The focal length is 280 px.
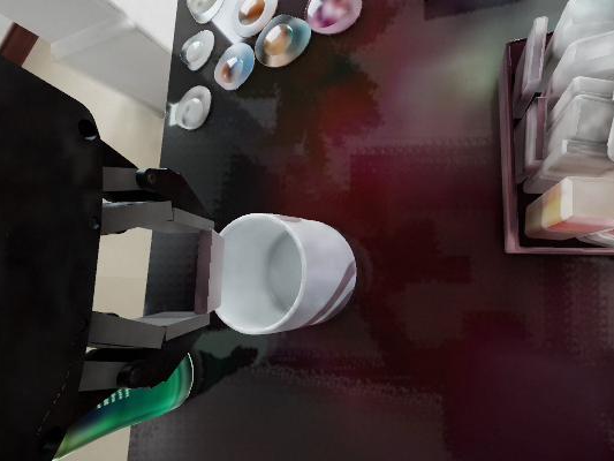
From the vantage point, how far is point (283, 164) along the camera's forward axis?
1.000 feet

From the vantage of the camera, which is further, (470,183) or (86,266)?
(470,183)

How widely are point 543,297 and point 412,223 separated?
4.19 inches

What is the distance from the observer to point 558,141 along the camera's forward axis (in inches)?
5.64

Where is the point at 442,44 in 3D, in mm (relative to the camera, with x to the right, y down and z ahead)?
(124, -168, 243)

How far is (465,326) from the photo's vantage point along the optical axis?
208 mm

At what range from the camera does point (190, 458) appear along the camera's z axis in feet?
1.018

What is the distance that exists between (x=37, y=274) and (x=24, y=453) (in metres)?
0.033

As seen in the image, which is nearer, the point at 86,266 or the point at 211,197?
the point at 86,266

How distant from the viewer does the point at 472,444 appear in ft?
0.645

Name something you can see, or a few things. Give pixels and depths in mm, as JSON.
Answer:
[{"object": "small rectangular block", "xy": [212, 286], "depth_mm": 158}, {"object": "white disc", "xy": [197, 45], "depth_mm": 387}, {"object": "white mug", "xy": [290, 255], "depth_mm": 280}, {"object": "teal beige disc", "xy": [285, 39], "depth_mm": 321}]

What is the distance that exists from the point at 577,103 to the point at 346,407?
26.5cm

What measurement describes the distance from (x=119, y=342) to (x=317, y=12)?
354mm

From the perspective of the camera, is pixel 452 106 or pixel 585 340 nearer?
pixel 585 340

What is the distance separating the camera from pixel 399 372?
226mm

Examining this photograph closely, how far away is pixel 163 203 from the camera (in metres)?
0.118

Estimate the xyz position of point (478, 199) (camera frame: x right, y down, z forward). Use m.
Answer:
(0.139, -0.025, 0.215)

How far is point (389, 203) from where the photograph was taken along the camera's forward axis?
24.7 centimetres
